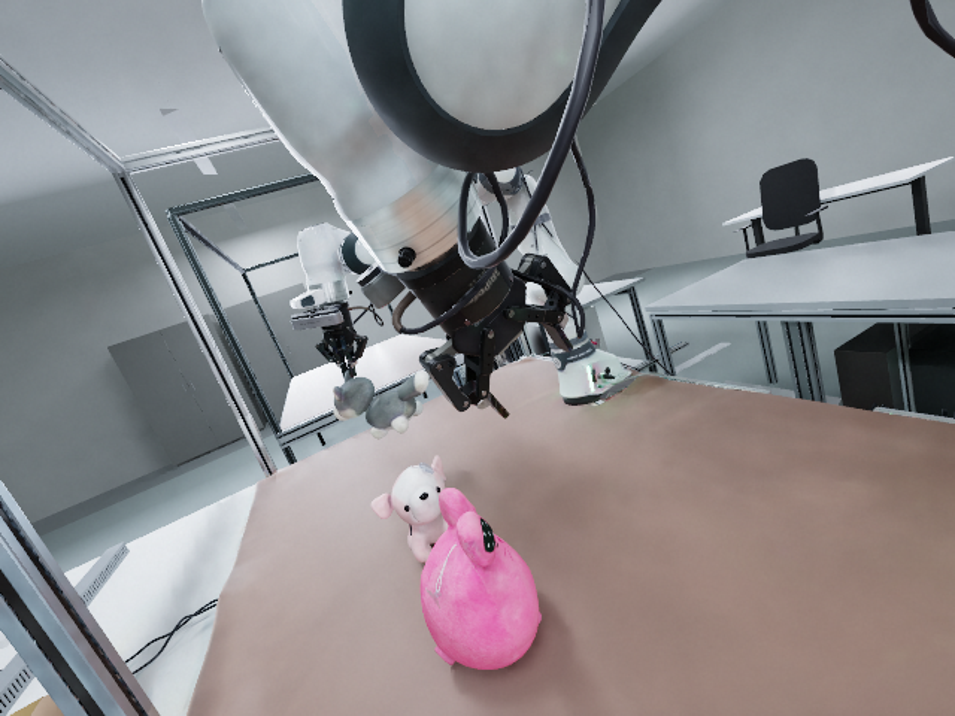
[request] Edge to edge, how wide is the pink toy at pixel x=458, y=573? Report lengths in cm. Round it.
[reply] ~15 centimeters
